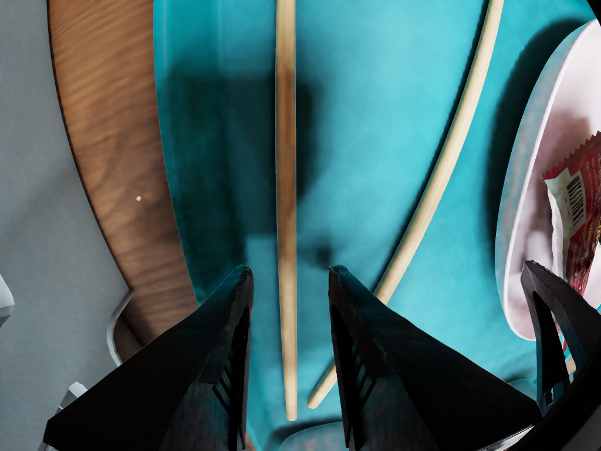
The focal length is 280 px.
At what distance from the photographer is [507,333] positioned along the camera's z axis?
0.145m

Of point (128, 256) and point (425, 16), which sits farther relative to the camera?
point (128, 256)

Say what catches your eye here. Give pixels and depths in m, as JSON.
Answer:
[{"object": "wooden chopstick", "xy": [287, 64], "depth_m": 0.071}]

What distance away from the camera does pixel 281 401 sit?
6.18 inches

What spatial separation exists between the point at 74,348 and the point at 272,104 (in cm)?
11.2

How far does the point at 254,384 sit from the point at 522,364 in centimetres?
22.7

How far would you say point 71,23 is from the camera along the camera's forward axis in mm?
63

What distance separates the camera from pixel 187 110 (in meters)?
0.072

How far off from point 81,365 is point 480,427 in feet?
0.396

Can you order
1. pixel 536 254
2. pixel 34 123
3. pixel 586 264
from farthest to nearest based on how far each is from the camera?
pixel 536 254 → pixel 586 264 → pixel 34 123

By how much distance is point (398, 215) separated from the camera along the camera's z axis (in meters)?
0.101

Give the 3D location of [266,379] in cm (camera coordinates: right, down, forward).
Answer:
(-2.0, 8.8, 14.4)

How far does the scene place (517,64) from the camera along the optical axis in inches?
2.91

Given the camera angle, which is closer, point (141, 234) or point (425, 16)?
point (425, 16)

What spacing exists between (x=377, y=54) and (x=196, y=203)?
0.074 meters

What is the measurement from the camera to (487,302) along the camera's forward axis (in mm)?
127

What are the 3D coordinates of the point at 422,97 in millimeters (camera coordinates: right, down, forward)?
(41, -43, 82)

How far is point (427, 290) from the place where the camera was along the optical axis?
0.390ft
